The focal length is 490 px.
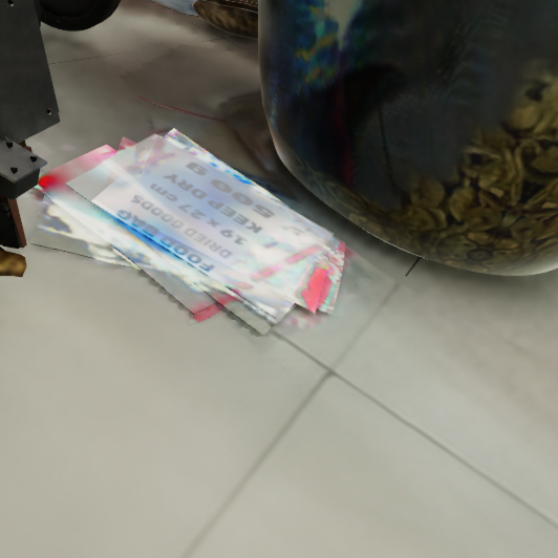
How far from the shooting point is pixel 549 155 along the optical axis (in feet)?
1.318

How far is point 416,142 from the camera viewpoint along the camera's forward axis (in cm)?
42.6

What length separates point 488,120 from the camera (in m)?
0.390

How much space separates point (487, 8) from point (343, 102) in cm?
14.4

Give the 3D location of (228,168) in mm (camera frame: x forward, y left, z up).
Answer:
(598, 63, 137)

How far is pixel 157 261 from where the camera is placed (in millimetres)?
456

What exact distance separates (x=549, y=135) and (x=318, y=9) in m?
0.227

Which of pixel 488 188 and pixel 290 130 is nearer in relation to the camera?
pixel 488 188

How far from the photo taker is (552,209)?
0.444m

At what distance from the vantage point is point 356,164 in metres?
0.481

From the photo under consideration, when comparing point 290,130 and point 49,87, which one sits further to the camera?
point 290,130

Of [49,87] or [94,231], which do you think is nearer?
[49,87]

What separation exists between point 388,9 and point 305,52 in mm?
104

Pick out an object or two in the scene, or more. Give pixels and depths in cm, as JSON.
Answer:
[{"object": "clear plastic bags", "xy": [90, 215], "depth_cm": 47.8}, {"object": "plastic food bag", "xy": [165, 187], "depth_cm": 52.6}]

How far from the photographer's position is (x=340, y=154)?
0.490 meters

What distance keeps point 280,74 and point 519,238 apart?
0.299 meters

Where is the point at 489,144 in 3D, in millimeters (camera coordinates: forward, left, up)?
(403, -178, 114)

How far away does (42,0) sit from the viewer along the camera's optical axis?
74.7 centimetres
